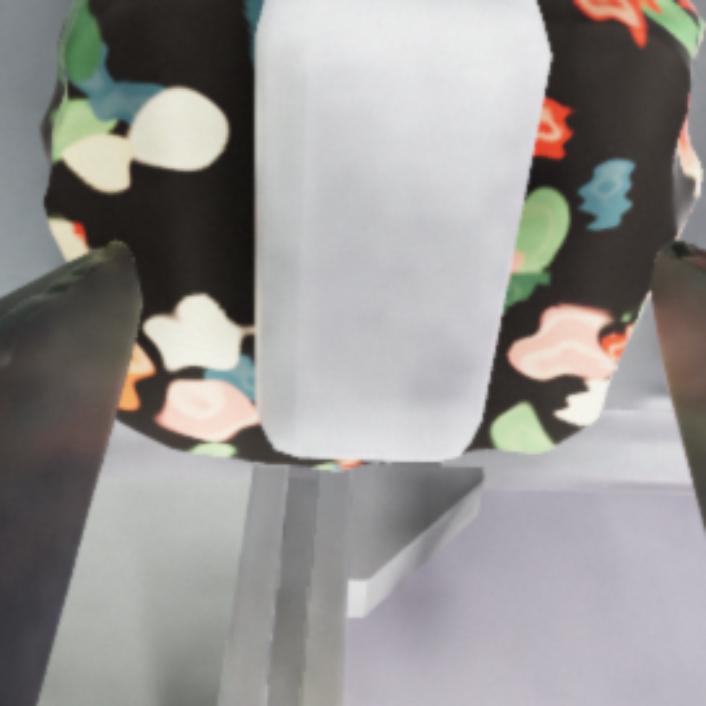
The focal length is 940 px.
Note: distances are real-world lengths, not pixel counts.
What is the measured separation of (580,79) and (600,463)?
0.564 ft

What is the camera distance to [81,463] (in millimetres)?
138

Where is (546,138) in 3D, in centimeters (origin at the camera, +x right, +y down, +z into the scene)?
(3.4, -3.7, 15.8)

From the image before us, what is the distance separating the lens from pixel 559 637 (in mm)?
280

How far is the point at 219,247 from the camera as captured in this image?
6.96 inches

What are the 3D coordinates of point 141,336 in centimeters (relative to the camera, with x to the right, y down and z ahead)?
(-4.1, -0.5, 19.3)

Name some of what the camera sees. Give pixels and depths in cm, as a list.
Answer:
- whitish box (364, 312): 14.6 cm

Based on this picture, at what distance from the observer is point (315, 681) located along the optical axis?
24.9 centimetres

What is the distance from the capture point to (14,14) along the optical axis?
0.20 m

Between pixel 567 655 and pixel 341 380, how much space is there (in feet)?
0.51

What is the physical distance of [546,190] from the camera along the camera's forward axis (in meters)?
0.17

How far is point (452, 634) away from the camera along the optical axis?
0.28 metres

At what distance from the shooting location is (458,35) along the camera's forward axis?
0.12 m
